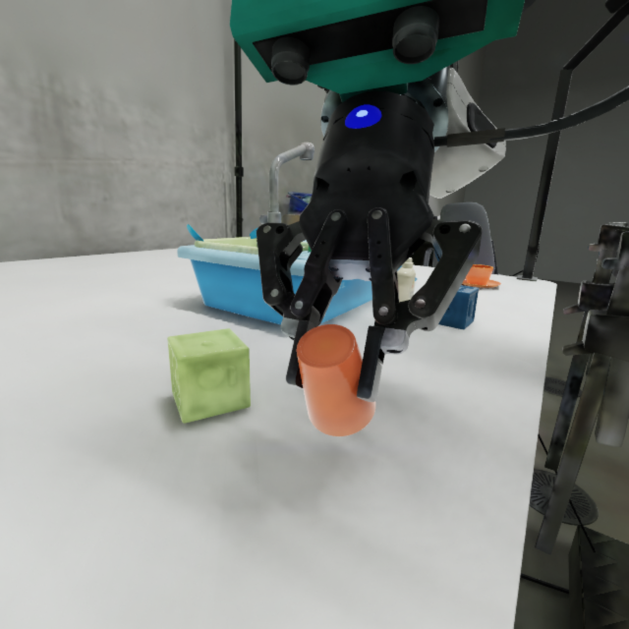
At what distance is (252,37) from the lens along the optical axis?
178mm

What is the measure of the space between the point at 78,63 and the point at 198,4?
0.526 m

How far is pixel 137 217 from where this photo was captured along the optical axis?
120.9cm

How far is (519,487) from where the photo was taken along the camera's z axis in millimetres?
220

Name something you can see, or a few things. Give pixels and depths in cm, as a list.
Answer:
- orange cup [340, 362]: 16.9 cm
- lime green cube [217, 378]: 27.5 cm
- blue toy sink [205, 255]: 53.1 cm
- grey toy faucet [305, 149]: 72.0 cm
- pale green dish rack [232, 246]: 52.0 cm

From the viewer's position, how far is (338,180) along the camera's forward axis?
0.219 meters

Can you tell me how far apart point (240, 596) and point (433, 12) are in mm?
264

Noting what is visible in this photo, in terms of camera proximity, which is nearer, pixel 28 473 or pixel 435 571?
pixel 435 571

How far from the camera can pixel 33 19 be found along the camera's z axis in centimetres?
89.9

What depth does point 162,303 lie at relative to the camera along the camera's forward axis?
1.977ft

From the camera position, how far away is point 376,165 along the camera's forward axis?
20.0 centimetres

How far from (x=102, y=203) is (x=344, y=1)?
1191 millimetres

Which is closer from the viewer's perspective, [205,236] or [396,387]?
[396,387]

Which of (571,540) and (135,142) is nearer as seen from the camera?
(571,540)

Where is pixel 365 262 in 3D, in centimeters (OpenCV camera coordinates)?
(2.9, -2.9, 20.3)

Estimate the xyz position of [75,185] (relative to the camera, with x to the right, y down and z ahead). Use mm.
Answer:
(-702, -379, 1041)

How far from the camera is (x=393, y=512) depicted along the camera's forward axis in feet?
0.654

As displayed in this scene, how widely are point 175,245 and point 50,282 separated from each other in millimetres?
656
